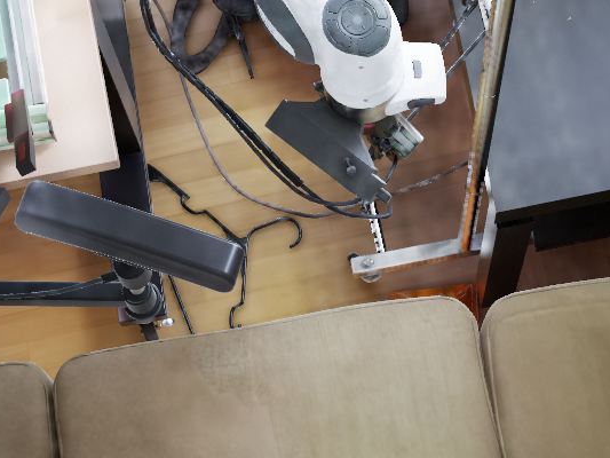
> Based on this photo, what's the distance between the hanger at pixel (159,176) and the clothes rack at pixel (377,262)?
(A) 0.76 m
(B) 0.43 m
B
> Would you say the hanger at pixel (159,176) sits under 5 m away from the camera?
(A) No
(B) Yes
B
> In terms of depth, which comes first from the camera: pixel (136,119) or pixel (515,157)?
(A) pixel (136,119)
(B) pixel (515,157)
B
